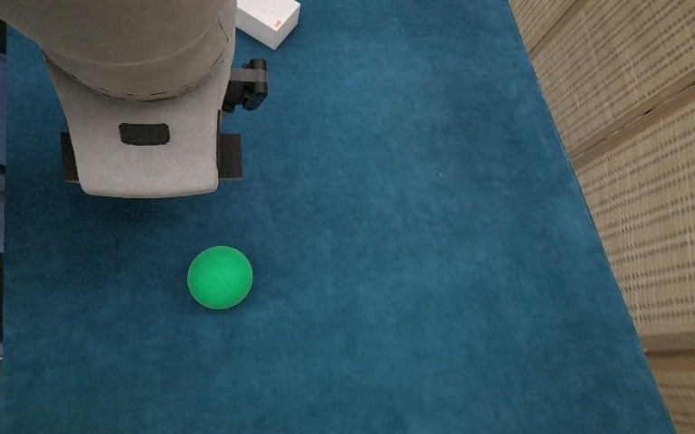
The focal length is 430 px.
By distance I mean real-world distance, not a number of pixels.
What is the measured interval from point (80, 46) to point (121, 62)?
0.053 feet

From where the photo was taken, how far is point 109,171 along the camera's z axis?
0.674ft

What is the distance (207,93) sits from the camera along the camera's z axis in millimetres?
207

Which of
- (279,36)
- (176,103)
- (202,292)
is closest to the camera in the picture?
(176,103)

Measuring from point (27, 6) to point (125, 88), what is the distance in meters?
0.07

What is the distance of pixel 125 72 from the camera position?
16.9 cm

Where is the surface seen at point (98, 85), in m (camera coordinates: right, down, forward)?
(-0.104, -0.055, 0.180)

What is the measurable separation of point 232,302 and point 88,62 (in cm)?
29.7

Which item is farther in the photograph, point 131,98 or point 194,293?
point 194,293

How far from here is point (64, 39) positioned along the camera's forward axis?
128 mm

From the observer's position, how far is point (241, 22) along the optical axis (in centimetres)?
56.6

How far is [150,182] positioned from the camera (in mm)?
212

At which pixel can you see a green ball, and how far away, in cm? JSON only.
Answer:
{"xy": [228, 268], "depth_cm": 41.3}

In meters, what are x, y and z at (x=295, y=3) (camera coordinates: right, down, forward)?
(-0.069, -0.282, 0.570)

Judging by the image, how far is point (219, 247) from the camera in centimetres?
43.2

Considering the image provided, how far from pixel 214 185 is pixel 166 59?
7.3 cm

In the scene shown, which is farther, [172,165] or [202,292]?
[202,292]

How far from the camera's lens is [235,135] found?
24.5 centimetres
